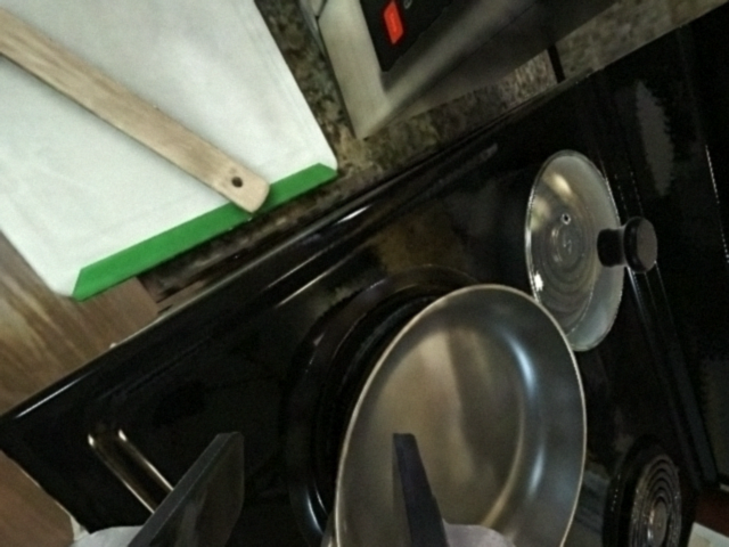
the clear glass pot lid at [566, 280] depth estimate:
11in
direct distance the wooden slotted spatula at [51, 60]–the clear glass pot lid at [566, 280]:
15in
greater camera distance (the wooden slotted spatula at [51, 60], the stove burner coil at [662, 517]):
the stove burner coil
the surface at [231, 419] z distance from camera:
6in
the surface at [395, 447] camera depth:
3in
